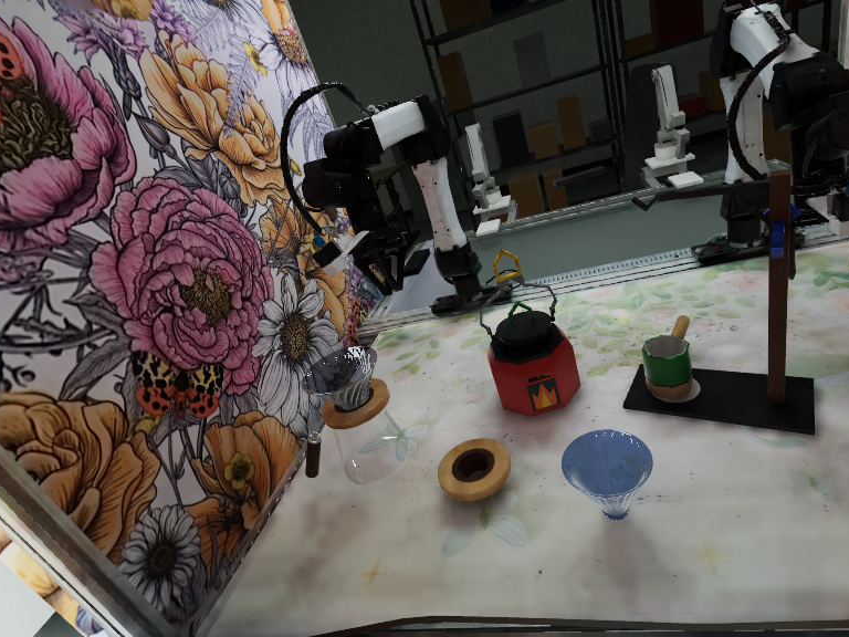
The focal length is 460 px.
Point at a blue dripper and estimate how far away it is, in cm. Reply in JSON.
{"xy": [610, 476], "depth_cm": 54.4}
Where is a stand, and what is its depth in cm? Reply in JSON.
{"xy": [773, 395], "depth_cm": 59.7}
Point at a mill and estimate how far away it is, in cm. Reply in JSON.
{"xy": [672, 382], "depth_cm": 64.4}
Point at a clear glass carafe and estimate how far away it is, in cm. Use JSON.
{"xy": [364, 457], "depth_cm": 66.3}
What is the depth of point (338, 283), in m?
1.17
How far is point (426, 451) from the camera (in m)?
0.72
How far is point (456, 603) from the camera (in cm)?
49.7
